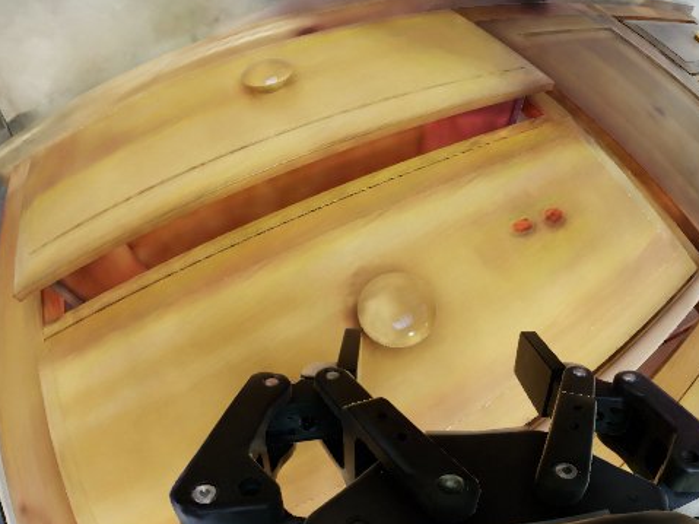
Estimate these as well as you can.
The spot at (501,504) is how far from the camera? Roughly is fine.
6 cm
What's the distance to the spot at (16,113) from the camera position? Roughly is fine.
38 cm
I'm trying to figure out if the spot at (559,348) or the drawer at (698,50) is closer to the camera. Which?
the spot at (559,348)
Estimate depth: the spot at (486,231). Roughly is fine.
26 cm
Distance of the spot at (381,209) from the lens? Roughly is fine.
27 cm
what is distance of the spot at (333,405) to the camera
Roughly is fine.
10 cm
